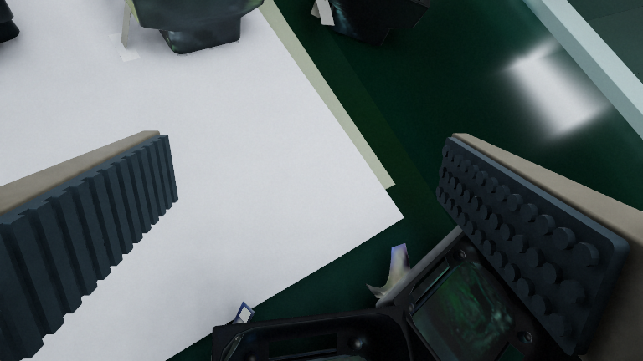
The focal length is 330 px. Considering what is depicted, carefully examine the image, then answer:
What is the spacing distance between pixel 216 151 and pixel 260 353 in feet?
0.406

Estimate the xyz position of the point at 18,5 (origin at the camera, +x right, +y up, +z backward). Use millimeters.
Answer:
(-200, 116, -215)

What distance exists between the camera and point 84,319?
0.158m

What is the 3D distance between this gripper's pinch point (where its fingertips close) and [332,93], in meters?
0.175

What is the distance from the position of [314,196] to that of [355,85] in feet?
0.374

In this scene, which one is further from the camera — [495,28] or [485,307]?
[495,28]

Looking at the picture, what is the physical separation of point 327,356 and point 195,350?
0.068 m

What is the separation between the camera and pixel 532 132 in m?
0.322

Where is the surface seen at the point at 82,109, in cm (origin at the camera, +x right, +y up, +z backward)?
(-14.6, 4.3, -19.9)

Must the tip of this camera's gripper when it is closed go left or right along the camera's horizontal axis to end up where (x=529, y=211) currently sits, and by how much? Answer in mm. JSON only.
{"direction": "right", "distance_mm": 38}

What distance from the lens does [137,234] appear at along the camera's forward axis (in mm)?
72

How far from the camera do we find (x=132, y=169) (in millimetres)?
70

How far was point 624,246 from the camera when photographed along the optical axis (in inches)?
1.56

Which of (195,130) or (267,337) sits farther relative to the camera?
(195,130)

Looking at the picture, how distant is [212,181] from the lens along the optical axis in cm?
20.4

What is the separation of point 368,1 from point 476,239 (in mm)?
256

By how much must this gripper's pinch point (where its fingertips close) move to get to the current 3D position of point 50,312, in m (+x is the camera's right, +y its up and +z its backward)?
(-0.036, -0.027, 0.055)

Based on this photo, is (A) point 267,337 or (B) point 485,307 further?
(B) point 485,307

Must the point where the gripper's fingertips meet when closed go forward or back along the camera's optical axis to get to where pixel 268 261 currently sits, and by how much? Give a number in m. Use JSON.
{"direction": "forward", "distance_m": 0.091}

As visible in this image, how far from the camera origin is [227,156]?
0.214 m

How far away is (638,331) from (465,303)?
0.178 metres

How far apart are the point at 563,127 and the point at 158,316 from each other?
15.77 inches

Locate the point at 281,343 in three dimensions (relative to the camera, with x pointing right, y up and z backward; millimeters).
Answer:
(-22, -91, -181)

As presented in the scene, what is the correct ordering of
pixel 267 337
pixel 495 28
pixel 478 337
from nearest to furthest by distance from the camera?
1. pixel 267 337
2. pixel 478 337
3. pixel 495 28

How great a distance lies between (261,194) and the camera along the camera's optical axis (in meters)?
0.210

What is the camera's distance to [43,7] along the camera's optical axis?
0.720 ft

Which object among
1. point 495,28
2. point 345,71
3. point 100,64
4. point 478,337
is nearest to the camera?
point 478,337
